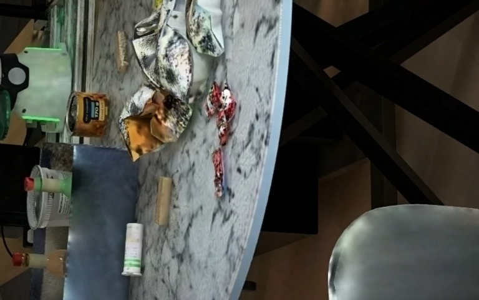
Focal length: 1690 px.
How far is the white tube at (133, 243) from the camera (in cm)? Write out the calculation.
Actual size ≈ 7.4 cm
Endpoints: (132, 266), (135, 223)
Apparent size = √((135 - 132)² + (266 - 223)²) = 43 px
Distance from the camera = focal length × actual size / apparent size = 1690 × 7.4 / 43 = 290.8 cm
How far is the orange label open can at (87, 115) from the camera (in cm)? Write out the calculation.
Actual size ≈ 8.3 cm
Endpoints: (86, 137), (89, 93)
Apparent size = √((89 - 86)² + (137 - 93)²) = 44 px
Distance from the camera = focal length × actual size / apparent size = 1690 × 8.3 / 44 = 318.8 cm
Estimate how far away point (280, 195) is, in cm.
384.4
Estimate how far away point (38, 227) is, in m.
3.140
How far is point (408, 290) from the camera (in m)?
1.960
